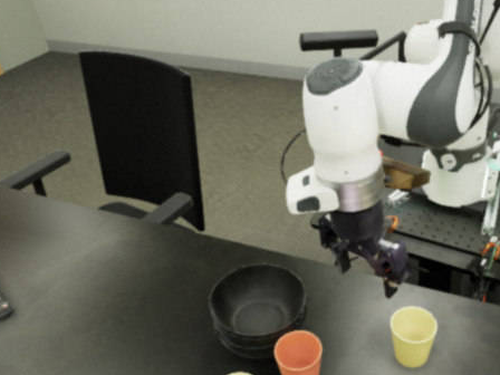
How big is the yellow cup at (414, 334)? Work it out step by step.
True size ~ 10.0 cm
Edges: (414, 306), (414, 366)
Apparent size = 366 - 306 = 60 px
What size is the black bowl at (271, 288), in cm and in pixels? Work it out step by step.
True size ~ 17.2 cm
Edges: (208, 306), (306, 296)
Apparent size = sqrt((306 - 208)**2 + (306 - 296)**2) = 99 px
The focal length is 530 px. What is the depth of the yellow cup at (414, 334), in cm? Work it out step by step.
Depth = focal length * true size / apparent size = 530 * 10.0 / 60 = 88.3 cm
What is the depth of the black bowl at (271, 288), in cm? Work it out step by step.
Depth = focal length * true size / apparent size = 530 * 17.2 / 99 = 92.1 cm
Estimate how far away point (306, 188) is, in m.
0.68
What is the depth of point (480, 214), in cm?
115.3
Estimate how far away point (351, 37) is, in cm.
115.6
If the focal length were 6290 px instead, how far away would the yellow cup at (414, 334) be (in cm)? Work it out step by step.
Depth = focal length * true size / apparent size = 6290 * 10.0 / 60 = 1048.3 cm
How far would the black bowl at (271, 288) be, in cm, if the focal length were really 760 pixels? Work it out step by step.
Depth = focal length * true size / apparent size = 760 * 17.2 / 99 = 132.0 cm
